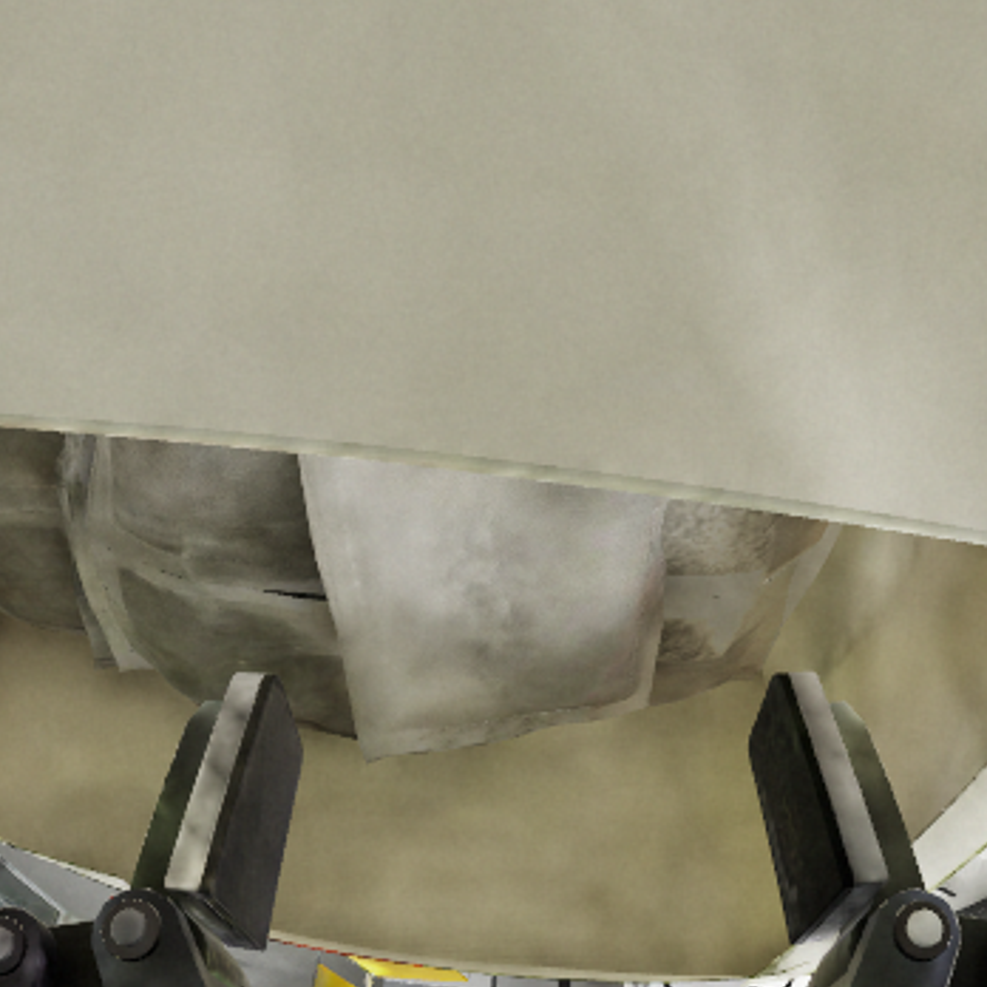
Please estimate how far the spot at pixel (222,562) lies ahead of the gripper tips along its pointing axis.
~0.027 m
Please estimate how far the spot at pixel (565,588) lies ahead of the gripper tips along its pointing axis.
~0.011 m
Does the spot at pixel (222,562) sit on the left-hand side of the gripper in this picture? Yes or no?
Yes
